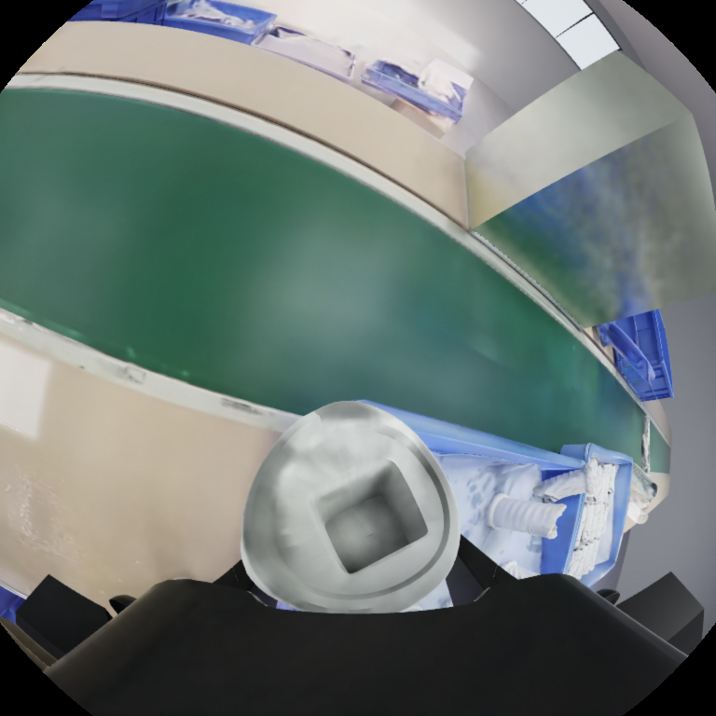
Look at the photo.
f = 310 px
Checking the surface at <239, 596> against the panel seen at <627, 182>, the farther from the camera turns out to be the panel seen at <627, 182>.
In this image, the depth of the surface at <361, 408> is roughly 8.6 cm.
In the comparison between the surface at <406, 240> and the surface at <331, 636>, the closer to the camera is the surface at <331, 636>.
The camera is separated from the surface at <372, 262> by 44.8 cm.
